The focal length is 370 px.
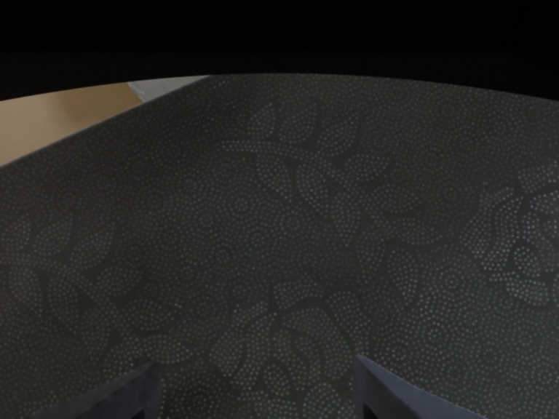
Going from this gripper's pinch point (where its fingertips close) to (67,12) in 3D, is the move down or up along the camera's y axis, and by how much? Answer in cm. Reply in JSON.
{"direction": "up", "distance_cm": 6.4}

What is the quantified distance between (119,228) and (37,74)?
23.0 centimetres

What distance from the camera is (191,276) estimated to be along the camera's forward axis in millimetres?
226

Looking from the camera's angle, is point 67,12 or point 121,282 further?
point 121,282

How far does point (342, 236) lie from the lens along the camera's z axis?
22.9 cm

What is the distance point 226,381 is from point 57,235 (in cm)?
13.7

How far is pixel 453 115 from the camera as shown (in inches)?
9.24

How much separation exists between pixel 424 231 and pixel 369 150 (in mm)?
61

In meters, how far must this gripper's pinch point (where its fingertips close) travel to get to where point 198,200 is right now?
0.133

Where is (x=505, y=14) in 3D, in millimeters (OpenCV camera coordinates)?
(12, -10, 19)

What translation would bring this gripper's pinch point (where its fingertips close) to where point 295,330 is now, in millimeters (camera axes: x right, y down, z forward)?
(17, 19, 104)

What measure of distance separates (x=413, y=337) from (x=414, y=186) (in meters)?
0.092

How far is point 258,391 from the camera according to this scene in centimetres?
22.1

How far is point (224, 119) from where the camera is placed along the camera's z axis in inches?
9.25

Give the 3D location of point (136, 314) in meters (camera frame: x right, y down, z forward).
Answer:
(-0.086, 0.064, 0.223)

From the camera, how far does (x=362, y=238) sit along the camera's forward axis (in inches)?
8.99

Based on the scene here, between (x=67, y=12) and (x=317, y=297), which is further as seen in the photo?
(x=317, y=297)

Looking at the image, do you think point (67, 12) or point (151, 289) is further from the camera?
point (151, 289)

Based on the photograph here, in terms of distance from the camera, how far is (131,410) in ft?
0.319

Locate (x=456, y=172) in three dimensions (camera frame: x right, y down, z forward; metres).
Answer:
(0.111, -0.023, 0.231)

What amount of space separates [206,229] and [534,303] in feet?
0.673

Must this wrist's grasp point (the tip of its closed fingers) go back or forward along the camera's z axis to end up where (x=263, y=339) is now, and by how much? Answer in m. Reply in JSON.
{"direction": "forward", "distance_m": 0.104}

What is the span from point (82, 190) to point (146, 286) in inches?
2.88

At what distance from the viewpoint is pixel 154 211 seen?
229 millimetres

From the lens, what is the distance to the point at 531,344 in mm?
222
